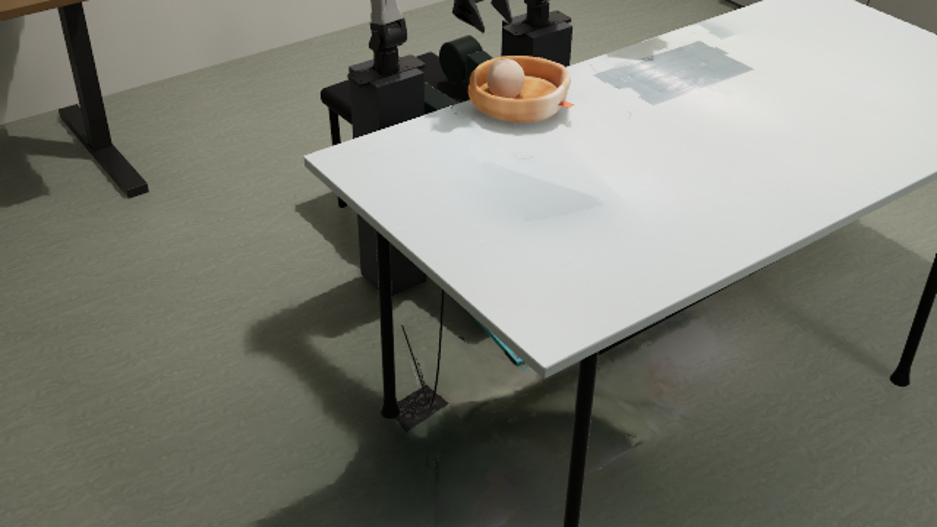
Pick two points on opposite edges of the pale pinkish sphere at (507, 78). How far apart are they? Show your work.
Real size ≈ 8.3 cm
Edge pixels: (486, 78), (523, 78)
Apparent size = 523 − 486 = 37 px
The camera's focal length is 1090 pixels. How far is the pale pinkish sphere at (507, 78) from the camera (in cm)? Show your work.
Depth = focal length × real size / apparent size = 1090 × 8.3 / 37 = 244.5 cm
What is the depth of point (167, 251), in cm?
329.9
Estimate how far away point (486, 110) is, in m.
2.391
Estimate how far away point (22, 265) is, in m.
3.232
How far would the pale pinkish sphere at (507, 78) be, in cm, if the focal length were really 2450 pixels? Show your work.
Depth = focal length × real size / apparent size = 2450 × 8.3 / 37 = 549.6 cm
